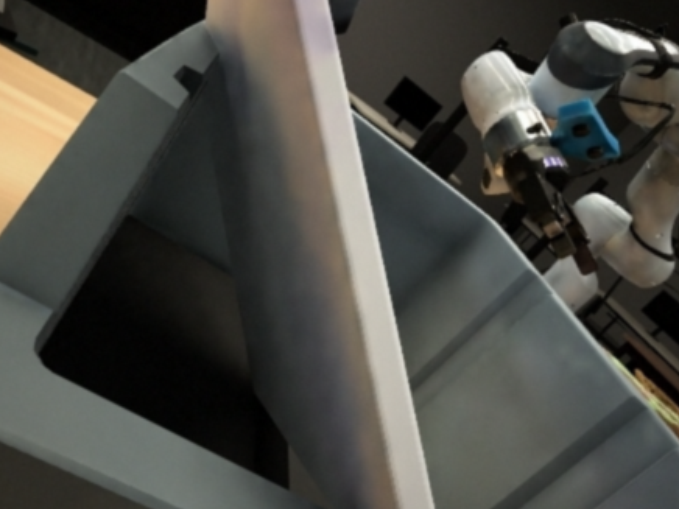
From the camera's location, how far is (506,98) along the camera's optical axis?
77.1 centimetres

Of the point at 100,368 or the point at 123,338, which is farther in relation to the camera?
the point at 123,338

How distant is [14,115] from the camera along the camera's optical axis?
437mm

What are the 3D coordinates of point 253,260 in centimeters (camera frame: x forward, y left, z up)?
(25.4, 3.9, -0.3)

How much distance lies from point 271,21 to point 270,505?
114 mm

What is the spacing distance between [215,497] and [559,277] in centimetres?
131.7

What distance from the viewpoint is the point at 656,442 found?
0.264 meters

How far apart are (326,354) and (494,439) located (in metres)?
0.222

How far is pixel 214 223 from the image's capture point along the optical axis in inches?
17.13

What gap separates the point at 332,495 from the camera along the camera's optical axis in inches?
6.64

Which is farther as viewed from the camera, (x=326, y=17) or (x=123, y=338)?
(x=123, y=338)

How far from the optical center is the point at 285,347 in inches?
8.11

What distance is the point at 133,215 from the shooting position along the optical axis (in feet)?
1.385

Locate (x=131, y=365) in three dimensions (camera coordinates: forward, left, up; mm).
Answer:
(302, 111, -59)

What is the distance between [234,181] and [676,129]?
39.82 inches

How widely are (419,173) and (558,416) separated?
8.12 inches

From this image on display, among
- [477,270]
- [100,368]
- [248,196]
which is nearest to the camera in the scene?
[248,196]

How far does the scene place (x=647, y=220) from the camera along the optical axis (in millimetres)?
1201

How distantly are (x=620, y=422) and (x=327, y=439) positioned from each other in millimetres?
186

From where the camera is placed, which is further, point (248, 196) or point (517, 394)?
point (517, 394)

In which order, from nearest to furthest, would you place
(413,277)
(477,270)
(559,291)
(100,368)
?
(100,368)
(477,270)
(413,277)
(559,291)

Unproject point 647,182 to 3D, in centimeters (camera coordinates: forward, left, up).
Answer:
(117.7, -62.7, 14.7)

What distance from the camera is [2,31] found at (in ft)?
3.975
